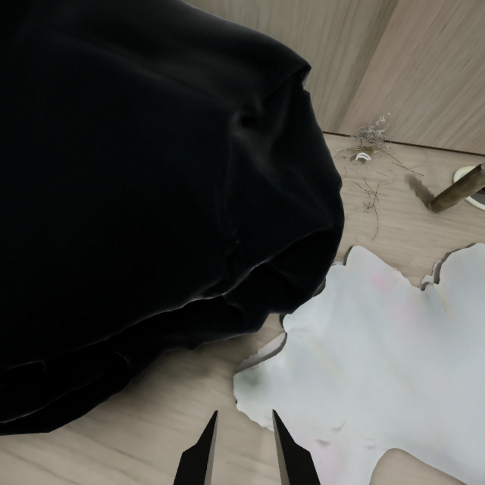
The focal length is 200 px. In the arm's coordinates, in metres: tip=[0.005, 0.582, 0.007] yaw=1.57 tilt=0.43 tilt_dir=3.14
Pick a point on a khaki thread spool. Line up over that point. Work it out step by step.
Khaki thread spool: at (441, 202)
Spot straight below the gripper: (244, 401)
Gap right in the picture ≈ 0.213 m
Gap up in the picture ≈ 0.175 m
Picture right, in the arm's axes = (cos(yaw), sin(yaw)) = (cos(1.57), sin(1.57)) = (0.001, 1.000)
Picture up, in the arm's axes = (-sin(yaw), cos(yaw)) = (-1.000, 0.001)
Move = gap right × picture right + gap up × picture up = 0.213 × (0.001, 1.000) + 0.175 × (-1.000, 0.001) = (-0.175, 0.213) m
Goal = tip + move = (0.005, 0.582) + (-0.175, 0.213) = (-0.170, 0.795) m
Distance to move = √((-0.175)² + 0.213²) = 0.276 m
Lined up before the move (within 0.02 m)? 0.276 ≥ 0.02, so no
